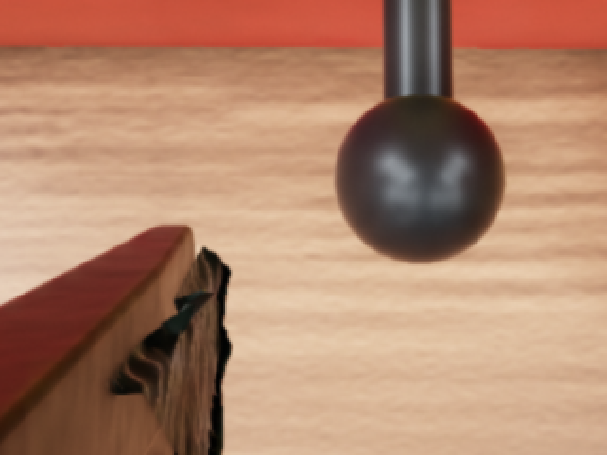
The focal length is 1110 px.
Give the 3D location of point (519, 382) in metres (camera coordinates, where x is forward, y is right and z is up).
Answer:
(0.160, 0.031, -0.022)

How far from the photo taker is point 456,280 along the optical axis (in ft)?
0.528

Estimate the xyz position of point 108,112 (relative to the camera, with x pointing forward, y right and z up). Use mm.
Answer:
(163, -29, 17)

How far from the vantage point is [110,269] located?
0.205 ft

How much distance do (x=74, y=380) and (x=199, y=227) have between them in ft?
0.384

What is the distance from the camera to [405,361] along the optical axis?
16.0cm

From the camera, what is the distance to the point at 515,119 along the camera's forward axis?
0.163 metres

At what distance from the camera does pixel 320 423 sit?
0.159 metres

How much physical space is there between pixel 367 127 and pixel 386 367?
0.206ft

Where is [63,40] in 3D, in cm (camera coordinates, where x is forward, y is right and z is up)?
(15.9, -3.5, 2.7)

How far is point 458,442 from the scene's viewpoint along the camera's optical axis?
0.521 ft

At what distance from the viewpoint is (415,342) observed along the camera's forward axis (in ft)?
0.526

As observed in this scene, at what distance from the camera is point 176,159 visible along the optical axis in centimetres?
16.3

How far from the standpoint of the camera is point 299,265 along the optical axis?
161mm
